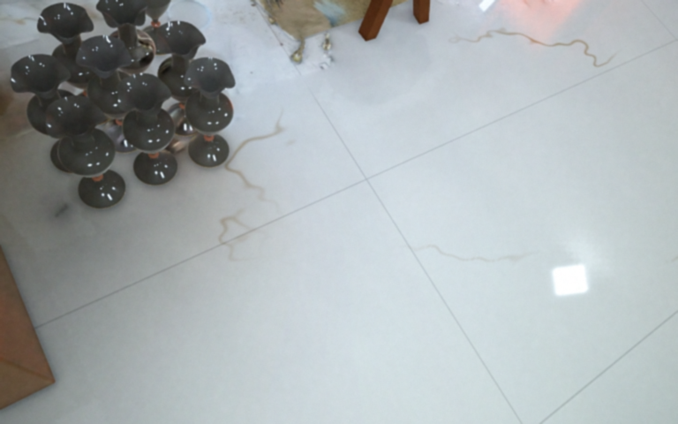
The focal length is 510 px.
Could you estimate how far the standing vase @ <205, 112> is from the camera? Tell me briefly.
That's 90.6 cm.
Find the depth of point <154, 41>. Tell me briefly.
Maybe 111.4 cm.
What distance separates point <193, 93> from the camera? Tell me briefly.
92.7 cm or so.
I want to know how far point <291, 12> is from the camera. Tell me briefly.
Looks like 126.6 cm.
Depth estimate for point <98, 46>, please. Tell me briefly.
Depth: 83.2 cm.
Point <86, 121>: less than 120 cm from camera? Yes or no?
Yes
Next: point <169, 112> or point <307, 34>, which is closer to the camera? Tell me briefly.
Point <169, 112> sits closer.
